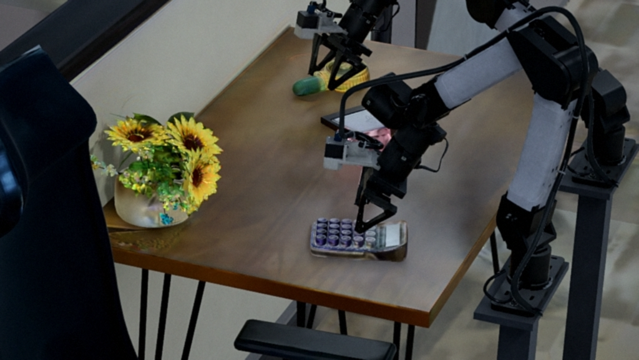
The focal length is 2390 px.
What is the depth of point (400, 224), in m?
3.897
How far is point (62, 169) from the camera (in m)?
3.617
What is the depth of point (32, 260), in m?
3.533
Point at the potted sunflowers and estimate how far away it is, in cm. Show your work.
Location: (153, 204)
Edge pixels: (102, 170), (219, 169)
Span in the image = √((219 − 102)² + (170 − 169)²) = 117 px
Real span ≈ 19.4 cm
Depth = focal length × real span ÷ span in the image = 2390 × 19.4 ÷ 117 = 396.3 cm
